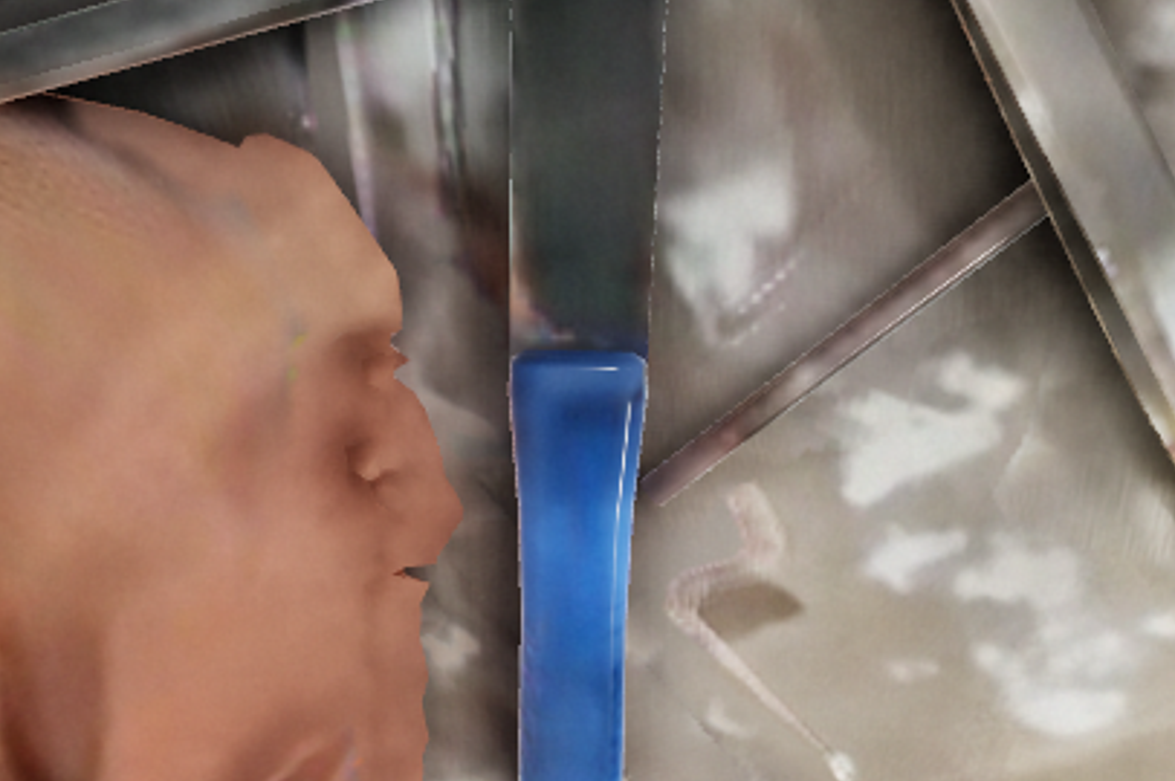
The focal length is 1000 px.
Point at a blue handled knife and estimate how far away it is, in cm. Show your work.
Location: (597, 209)
Edge pixels: (509, 361), (647, 363)
Apparent size = √((647 − 509)² + (363 − 361)²) = 138 px
Physical size ≈ 1.6 cm
Distance from the camera = focal length × physical size / apparent size = 1000 × 1.6 / 138 = 11.6 cm
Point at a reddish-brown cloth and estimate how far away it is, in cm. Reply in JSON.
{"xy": [65, 417], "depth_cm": 11.0}
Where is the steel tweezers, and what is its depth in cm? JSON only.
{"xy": [1156, 299], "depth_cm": 10.9}
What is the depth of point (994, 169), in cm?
11.2
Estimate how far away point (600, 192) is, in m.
0.109
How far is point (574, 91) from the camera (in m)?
0.104
